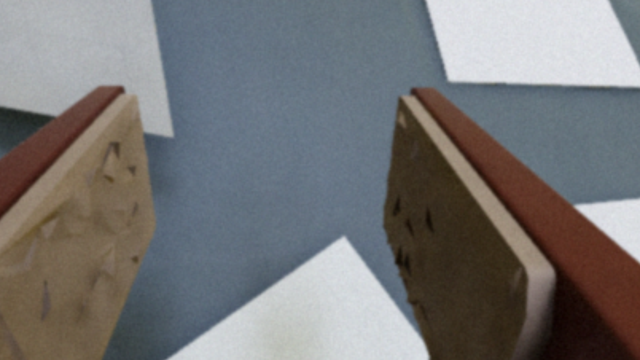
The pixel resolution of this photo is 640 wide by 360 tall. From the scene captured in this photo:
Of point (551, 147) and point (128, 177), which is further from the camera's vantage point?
point (551, 147)

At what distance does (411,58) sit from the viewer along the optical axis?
0.186 meters

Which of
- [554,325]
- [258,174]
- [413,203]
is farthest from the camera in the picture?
[258,174]

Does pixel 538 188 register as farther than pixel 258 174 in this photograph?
No

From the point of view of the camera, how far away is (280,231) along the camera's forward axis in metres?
0.145

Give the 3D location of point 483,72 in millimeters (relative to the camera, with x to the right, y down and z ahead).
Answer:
(66, -44, 190)

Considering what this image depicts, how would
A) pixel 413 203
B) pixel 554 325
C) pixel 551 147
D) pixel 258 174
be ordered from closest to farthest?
1. pixel 554 325
2. pixel 413 203
3. pixel 258 174
4. pixel 551 147

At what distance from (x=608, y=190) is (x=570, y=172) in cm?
1.6

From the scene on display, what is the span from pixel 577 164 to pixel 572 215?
6.63 inches

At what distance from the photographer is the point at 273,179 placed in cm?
15.1

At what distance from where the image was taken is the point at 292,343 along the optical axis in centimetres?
13.1

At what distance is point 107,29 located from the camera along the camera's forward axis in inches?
3.58

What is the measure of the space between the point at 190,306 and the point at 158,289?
10 mm

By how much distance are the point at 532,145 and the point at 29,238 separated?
18.2 cm

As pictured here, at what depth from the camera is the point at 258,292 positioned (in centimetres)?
13.6

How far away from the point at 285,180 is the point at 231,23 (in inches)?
2.59

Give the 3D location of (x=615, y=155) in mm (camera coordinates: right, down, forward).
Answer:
(119, -10, 193)

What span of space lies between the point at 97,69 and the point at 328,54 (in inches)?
3.79

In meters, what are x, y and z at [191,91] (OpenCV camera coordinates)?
(-0.044, -0.030, 0.156)

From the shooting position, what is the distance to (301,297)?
5.36 inches

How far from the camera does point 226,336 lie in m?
0.127

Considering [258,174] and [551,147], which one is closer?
[258,174]

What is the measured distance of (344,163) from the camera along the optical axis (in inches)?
6.29
